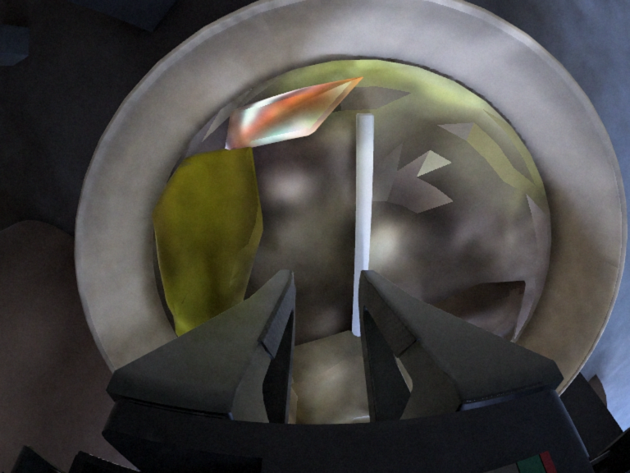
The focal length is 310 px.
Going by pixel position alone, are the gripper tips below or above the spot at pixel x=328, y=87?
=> Below
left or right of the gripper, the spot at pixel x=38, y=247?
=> Left
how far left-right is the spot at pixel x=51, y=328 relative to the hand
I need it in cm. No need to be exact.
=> Left: 20 centimeters
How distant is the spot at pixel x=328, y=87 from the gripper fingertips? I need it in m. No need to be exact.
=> Roughly 0.07 meters
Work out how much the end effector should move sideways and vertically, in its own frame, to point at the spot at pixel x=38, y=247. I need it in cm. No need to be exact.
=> Left: 25 centimeters; down: 3 centimeters
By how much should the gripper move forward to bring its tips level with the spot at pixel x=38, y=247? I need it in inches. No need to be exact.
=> Roughly 3 inches
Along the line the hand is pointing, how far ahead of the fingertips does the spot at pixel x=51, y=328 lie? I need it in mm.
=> Roughly 16 millimeters
